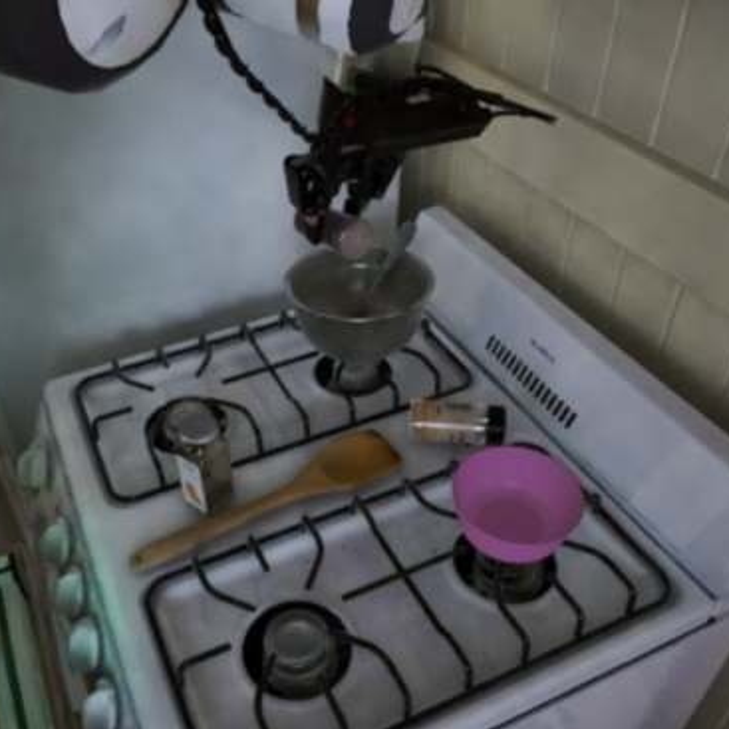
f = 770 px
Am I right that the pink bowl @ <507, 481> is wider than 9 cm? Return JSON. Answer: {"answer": true}
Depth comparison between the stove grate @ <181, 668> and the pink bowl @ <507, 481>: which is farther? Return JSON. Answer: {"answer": "pink bowl"}
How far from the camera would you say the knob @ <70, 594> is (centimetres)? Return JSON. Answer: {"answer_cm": 80.1}
